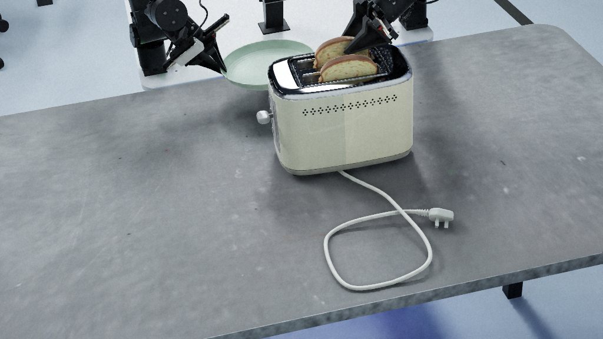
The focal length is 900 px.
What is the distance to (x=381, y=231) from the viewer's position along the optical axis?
150.1 cm

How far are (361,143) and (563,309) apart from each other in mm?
1045

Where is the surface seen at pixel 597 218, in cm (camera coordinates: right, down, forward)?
(48.8, 8.1, 148.9)

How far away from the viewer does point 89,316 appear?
4.526ft

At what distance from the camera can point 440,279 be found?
1.394 m

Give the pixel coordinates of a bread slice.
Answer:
(330, 70)

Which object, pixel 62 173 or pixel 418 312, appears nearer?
pixel 62 173

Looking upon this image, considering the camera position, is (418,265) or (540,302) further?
(540,302)

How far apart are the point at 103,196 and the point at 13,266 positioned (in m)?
0.217

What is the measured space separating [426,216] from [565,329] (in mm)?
970

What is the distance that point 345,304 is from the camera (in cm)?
136.3

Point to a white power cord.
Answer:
(432,216)

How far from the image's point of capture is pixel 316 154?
159.8 centimetres

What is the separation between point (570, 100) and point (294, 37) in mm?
645

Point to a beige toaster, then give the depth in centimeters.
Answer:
(332, 127), 157.1 centimeters

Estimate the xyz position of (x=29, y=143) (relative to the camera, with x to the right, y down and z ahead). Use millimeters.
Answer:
(-542, -52, 1801)

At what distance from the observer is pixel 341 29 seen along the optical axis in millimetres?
2107

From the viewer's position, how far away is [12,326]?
54.06 inches

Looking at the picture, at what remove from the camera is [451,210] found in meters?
1.532

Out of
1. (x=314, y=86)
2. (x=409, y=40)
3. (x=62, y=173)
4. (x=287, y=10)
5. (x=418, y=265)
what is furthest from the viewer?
(x=287, y=10)
